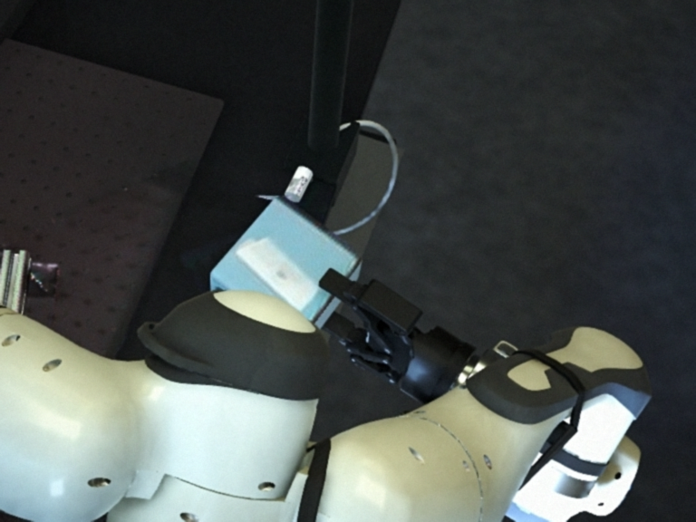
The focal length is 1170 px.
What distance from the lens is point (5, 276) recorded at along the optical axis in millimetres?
1142

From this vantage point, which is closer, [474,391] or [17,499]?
[17,499]

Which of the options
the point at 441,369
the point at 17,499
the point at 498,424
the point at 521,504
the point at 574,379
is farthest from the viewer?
the point at 441,369

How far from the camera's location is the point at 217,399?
2.230 ft

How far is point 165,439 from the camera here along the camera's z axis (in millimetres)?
682

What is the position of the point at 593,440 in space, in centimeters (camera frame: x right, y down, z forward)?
(20.6, 15.1, 97.8)

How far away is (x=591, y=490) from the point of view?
3.351ft

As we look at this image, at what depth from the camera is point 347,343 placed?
120.2 cm

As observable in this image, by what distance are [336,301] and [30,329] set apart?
1.710 feet

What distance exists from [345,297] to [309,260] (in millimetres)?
68

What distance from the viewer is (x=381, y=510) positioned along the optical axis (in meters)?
0.70

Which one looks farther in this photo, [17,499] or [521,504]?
[521,504]

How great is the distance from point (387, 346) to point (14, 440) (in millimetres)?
543

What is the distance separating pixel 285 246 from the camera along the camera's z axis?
117.1cm

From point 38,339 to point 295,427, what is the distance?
0.526 ft

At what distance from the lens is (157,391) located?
67.9 centimetres

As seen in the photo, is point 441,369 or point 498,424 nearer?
point 498,424

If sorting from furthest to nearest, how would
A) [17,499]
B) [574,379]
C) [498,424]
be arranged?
[574,379]
[498,424]
[17,499]

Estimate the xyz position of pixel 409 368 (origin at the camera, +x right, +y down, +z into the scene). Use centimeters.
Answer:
(5.9, 10.3, 111.6)

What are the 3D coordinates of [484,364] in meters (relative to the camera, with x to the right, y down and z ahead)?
(0.129, 0.098, 1.104)

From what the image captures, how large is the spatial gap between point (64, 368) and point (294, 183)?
1.941 ft

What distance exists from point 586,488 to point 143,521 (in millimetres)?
452

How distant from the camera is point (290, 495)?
714 millimetres
